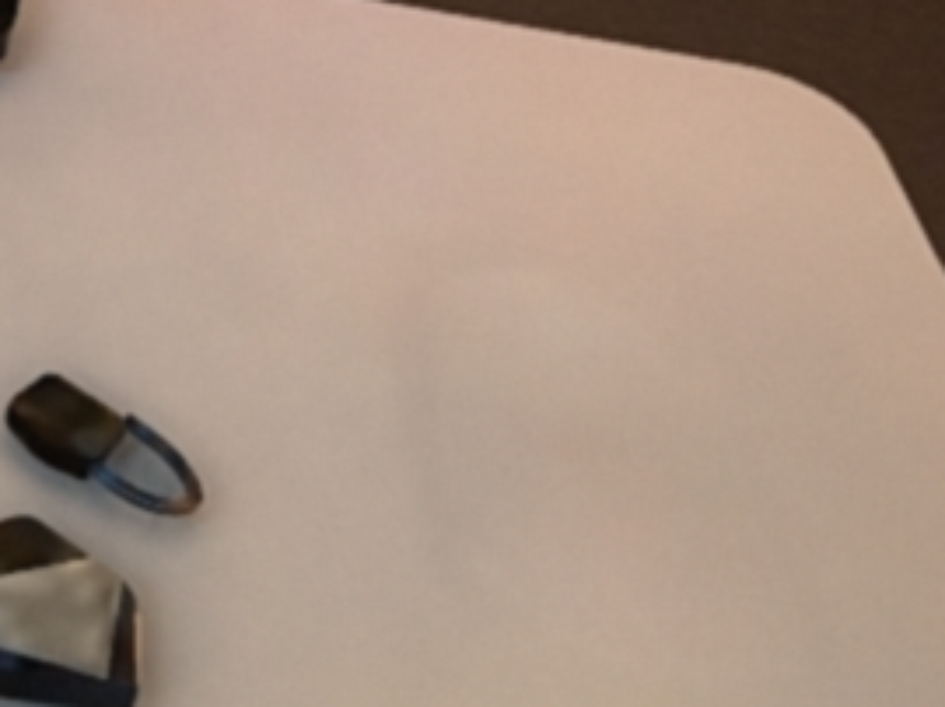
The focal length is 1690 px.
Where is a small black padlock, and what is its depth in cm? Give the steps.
Position in the image: (78, 425)
Edges: (14, 399), (202, 502)
Span in pixels = sqrt((202 - 14)^2 + (502 - 399)^2) = 214 px
True span: about 5.2 cm
Depth = focal length * true span / span in pixels = 1690 * 5.2 / 214 = 41.1 cm
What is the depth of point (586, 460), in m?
0.451
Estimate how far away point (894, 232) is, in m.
0.570
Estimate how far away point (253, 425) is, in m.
0.435
